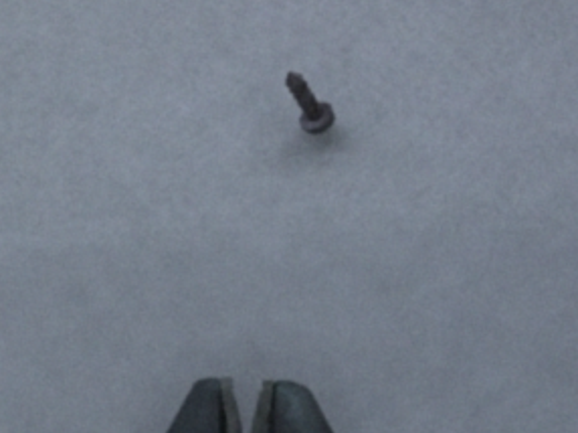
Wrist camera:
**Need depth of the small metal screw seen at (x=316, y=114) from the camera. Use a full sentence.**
Along the camera's viewing axis, the small metal screw seen at (x=316, y=114) is 132 mm out.

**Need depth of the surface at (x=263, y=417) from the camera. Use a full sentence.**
Along the camera's viewing axis, the surface at (x=263, y=417) is 89 mm out.

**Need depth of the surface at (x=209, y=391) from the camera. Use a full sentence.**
Along the camera's viewing axis, the surface at (x=209, y=391) is 93 mm out.

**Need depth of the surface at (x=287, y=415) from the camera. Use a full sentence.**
Along the camera's viewing axis, the surface at (x=287, y=415) is 90 mm out.

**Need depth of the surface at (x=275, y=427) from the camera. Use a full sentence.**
Along the camera's viewing axis, the surface at (x=275, y=427) is 87 mm out.

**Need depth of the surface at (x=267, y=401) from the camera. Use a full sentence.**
Along the camera's viewing axis, the surface at (x=267, y=401) is 92 mm out.

